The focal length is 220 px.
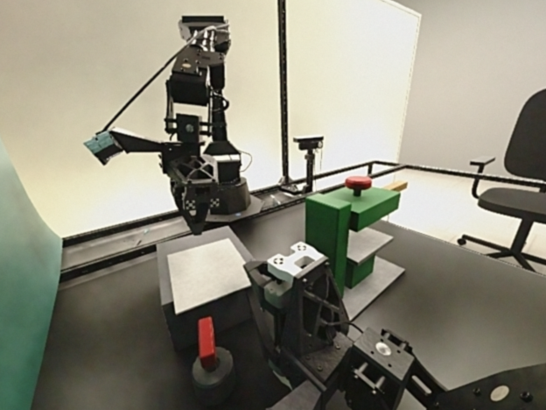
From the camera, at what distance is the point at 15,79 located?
0.596 metres

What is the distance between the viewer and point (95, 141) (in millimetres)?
249

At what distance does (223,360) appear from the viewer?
0.248 meters

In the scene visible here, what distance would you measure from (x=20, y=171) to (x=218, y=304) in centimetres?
76.6

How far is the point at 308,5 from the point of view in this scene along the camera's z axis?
1.036 metres

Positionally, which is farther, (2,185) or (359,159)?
(359,159)

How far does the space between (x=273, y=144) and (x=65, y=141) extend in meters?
0.780

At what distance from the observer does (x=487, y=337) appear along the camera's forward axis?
0.291 meters

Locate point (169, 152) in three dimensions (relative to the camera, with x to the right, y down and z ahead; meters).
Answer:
(-0.140, -0.070, 0.306)

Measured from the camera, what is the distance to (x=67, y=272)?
0.435 metres

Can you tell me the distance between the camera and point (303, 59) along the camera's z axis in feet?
3.601

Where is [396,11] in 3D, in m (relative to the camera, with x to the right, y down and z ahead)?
(0.785, -1.218, 1.409)

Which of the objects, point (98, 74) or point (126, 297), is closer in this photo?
point (126, 297)

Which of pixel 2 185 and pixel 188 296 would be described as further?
pixel 2 185

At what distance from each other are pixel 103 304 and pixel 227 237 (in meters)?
0.228

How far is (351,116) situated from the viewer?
4.675 feet

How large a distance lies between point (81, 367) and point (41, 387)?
3.7 centimetres
